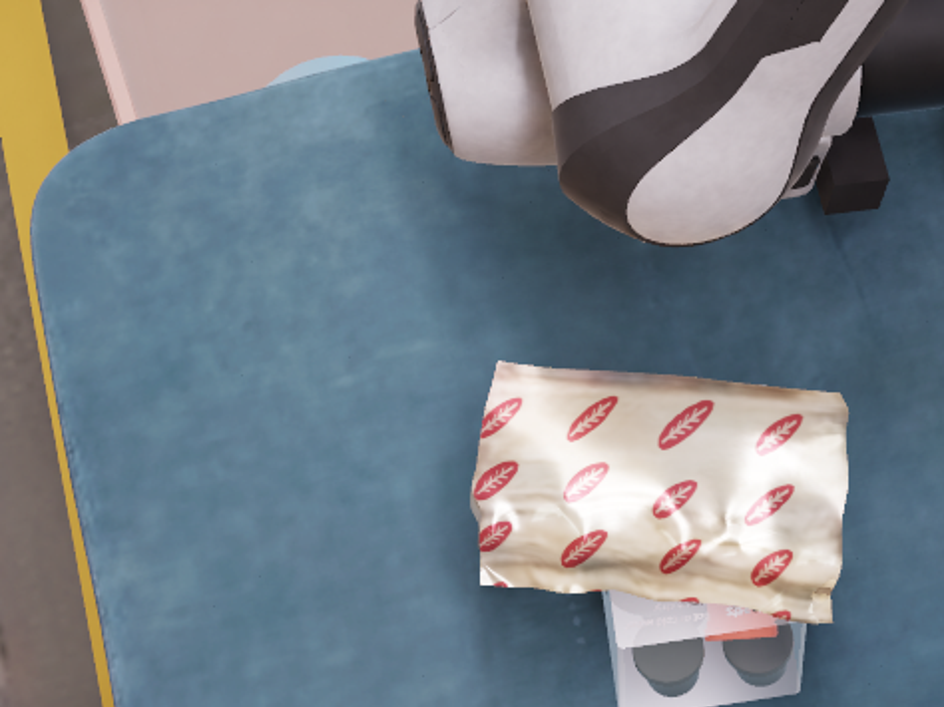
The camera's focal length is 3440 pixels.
In real life, the food packet is about 0.5 ft long.
To grasp the food packet, the gripper must open about 0.3 ft.
